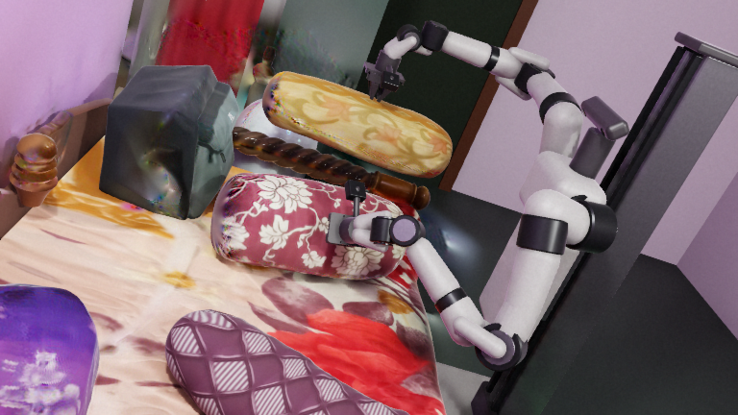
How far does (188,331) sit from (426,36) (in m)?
0.937

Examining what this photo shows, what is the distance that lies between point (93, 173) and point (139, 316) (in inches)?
22.29

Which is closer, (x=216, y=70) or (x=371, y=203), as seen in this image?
(x=371, y=203)

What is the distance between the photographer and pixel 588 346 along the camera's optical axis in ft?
8.874

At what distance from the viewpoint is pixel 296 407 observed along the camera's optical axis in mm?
1062

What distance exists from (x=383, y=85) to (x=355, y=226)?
0.395 metres

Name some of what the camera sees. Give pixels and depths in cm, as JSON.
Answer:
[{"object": "dark grey angular block", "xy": [172, 137], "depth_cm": 147.2}, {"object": "gold patterned bolster pillow", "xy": [288, 94], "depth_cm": 163.8}]

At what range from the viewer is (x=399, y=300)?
1636 mm

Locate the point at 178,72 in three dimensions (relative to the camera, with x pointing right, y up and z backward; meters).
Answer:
(-0.483, 0.342, -1.703)

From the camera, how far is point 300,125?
1652mm

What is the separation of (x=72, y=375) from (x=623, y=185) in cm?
106.6

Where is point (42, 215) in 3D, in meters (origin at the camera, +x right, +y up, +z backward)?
(-0.692, -0.017, -1.428)

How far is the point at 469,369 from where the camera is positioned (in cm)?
226.8

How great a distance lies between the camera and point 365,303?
1.570 metres

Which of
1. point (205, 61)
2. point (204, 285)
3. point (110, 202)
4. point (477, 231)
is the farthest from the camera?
point (477, 231)

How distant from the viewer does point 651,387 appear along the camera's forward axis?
259.8 cm

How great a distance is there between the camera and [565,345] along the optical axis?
1.536m

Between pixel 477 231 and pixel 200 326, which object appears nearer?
pixel 200 326
